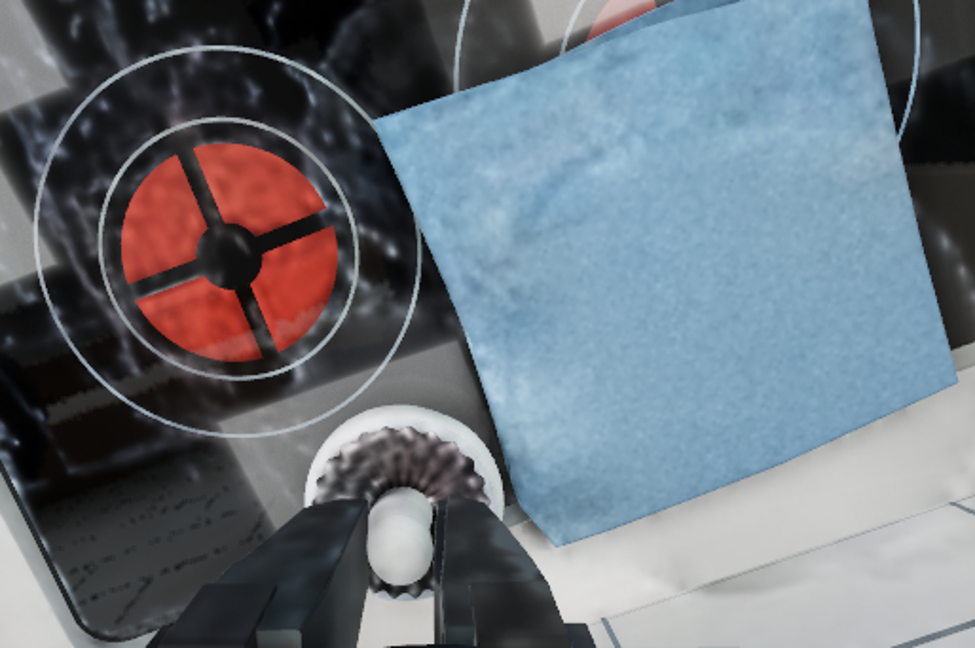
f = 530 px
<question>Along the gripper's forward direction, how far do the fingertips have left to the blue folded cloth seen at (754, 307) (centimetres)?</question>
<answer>2.1 centimetres.</answer>
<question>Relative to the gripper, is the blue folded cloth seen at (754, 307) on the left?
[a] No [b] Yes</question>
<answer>[a]</answer>
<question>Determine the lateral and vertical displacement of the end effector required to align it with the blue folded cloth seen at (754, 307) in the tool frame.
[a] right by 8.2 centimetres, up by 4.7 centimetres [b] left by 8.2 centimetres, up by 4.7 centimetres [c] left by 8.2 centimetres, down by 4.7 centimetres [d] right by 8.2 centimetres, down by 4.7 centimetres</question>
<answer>[a]</answer>
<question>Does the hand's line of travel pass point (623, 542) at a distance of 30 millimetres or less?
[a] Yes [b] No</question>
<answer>[b]</answer>
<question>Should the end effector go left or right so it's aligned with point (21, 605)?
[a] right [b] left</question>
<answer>[b]</answer>
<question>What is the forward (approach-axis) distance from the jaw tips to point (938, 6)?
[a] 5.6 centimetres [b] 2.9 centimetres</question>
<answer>[b]</answer>
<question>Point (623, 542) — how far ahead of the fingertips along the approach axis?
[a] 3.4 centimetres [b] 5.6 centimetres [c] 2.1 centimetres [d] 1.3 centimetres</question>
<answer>[a]</answer>
